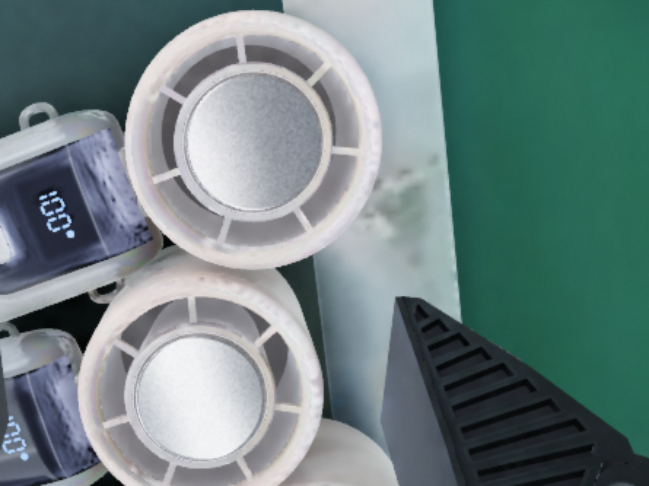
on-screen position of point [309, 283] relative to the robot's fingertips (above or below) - Above.
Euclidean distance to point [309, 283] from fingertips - 3.8 inches.
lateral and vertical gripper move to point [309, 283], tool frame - 1.2 inches right and 1.5 inches down.
